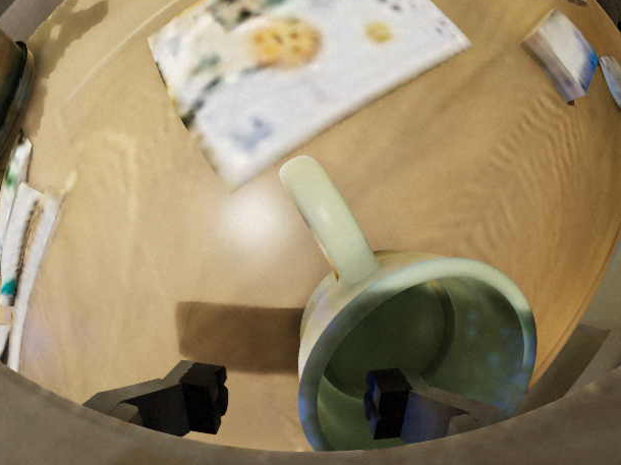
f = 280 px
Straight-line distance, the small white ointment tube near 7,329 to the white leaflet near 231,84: 31.4 cm.
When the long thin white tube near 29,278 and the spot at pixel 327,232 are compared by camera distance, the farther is the long thin white tube near 29,278.
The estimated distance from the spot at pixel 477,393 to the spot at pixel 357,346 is 7.4 cm.
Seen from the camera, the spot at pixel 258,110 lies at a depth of 16.1 cm.
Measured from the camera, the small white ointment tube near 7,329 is 15.2 cm away.
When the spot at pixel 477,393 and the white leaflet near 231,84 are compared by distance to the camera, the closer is the spot at pixel 477,393.
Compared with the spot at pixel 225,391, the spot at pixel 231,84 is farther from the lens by 8.1 cm.
